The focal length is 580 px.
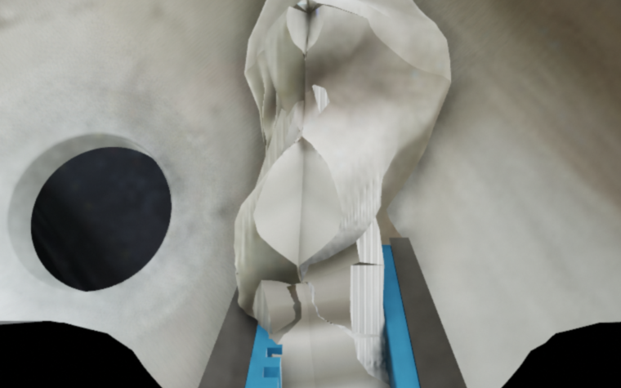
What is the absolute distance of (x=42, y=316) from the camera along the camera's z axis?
0.13 m

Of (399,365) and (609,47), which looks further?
(609,47)

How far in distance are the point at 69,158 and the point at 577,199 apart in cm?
12.2

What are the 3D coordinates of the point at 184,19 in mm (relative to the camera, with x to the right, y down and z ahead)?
(-29, -40, 135)

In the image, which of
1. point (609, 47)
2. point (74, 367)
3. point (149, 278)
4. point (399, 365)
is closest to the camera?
point (74, 367)

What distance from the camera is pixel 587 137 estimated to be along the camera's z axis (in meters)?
0.12

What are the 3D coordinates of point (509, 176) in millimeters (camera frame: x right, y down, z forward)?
(41, -4, 119)

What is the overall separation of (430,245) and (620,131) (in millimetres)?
44

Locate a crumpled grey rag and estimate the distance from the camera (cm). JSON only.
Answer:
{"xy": [331, 176], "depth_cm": 7.9}

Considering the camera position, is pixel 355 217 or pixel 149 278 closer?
pixel 355 217

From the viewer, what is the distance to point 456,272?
0.12 m

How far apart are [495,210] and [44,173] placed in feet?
0.36

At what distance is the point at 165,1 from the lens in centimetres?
13.6

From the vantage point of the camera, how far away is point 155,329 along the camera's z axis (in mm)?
124

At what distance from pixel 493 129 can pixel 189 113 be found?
0.07 m

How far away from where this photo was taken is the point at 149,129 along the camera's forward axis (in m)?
0.14

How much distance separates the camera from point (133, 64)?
0.14m

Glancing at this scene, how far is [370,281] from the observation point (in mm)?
83
